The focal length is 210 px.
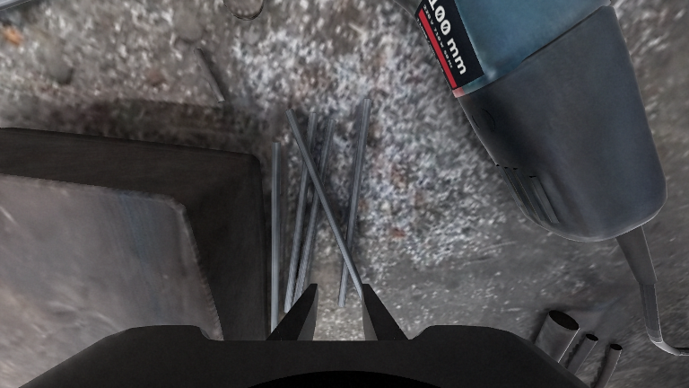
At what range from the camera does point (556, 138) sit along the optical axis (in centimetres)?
8.6

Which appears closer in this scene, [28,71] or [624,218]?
[624,218]

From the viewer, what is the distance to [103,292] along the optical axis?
0.09 meters

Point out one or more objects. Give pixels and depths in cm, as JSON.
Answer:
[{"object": "short steel rod", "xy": [366, 105], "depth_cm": 13.3}, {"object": "dark power cord", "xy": [648, 309], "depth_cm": 13.4}]

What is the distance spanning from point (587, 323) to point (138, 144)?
37.2 centimetres

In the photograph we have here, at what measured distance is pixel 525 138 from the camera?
92 millimetres

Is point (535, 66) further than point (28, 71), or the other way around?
point (28, 71)

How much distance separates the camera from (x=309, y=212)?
0.16m

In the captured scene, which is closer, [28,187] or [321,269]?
[28,187]

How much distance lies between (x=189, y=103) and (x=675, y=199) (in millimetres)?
325

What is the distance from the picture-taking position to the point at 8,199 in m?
0.08

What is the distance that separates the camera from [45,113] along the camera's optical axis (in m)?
0.13

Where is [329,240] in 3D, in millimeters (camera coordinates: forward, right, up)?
(161, -11, -35)

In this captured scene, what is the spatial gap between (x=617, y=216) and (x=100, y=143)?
0.877 ft

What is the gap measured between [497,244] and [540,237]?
3.0 cm

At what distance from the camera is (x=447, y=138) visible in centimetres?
13.8

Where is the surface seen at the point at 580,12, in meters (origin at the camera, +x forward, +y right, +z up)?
(0.074, 0.083, 0.064)

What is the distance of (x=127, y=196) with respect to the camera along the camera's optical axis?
7.5 cm
